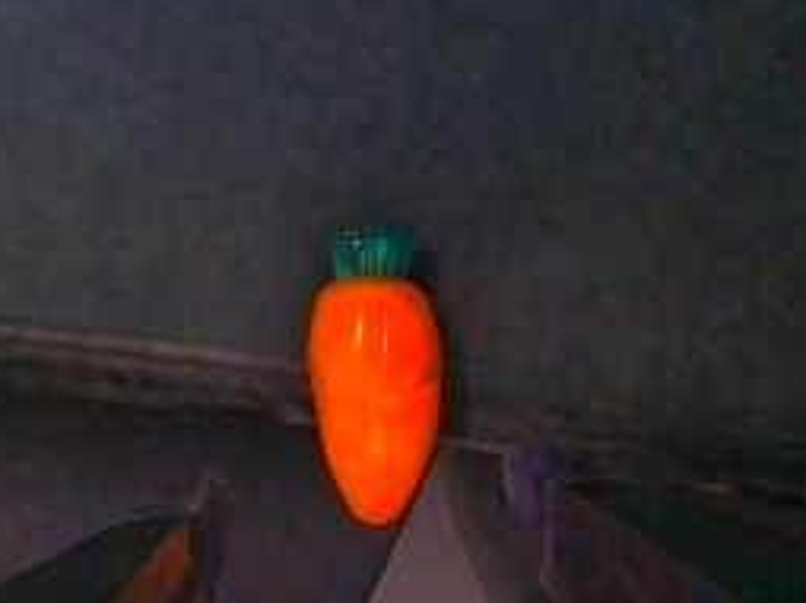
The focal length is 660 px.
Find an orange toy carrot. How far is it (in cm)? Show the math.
Location: (385, 455)
Opposite edges: (374, 229), (374, 522)
Size in the image = 522 - 229 = 293 px
Physical size ≈ 8.3 cm
Distance from the camera = focal length × physical size / size in the image = 660 × 8.3 / 293 = 18.7 cm
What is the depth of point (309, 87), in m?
0.18
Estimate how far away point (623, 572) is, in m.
0.10
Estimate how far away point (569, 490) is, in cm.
11.5
